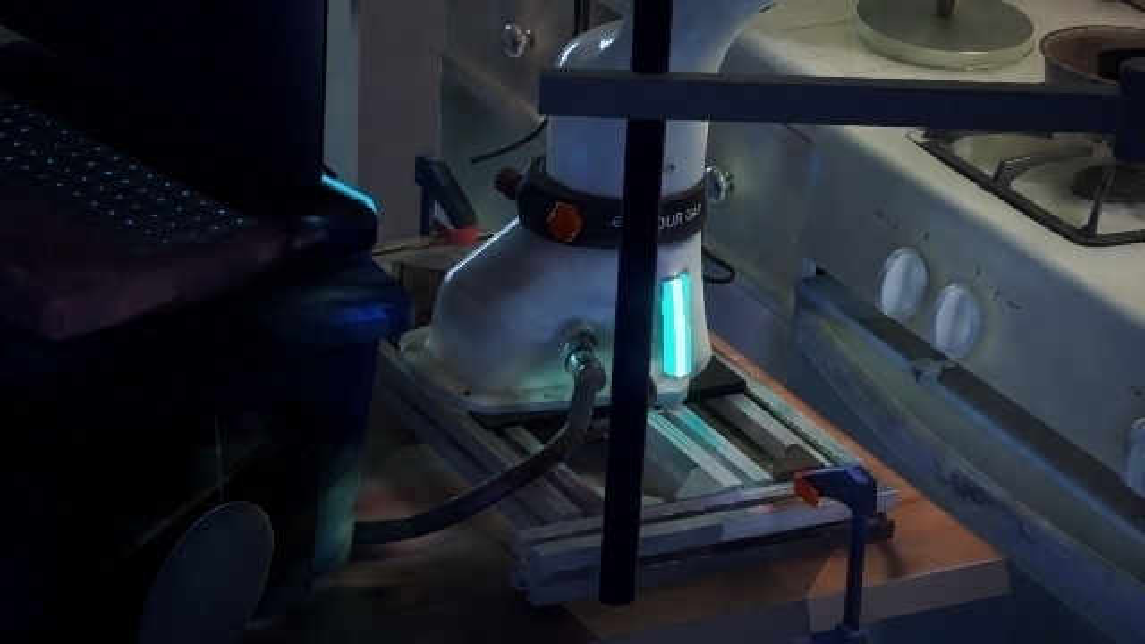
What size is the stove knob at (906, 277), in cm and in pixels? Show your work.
True size ≈ 5.3 cm
Edges: (888, 314), (919, 252)
Apparent size = √((919 - 888)² + (314 - 252)²) = 69 px
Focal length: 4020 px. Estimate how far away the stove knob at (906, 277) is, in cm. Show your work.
Distance = focal length × true size / apparent size = 4020 × 5.3 / 69 = 308.8 cm
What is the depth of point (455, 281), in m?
2.79
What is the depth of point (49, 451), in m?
2.46
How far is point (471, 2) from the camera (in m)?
3.84
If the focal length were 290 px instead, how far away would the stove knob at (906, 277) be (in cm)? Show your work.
Distance = focal length × true size / apparent size = 290 × 5.3 / 69 = 22.3 cm
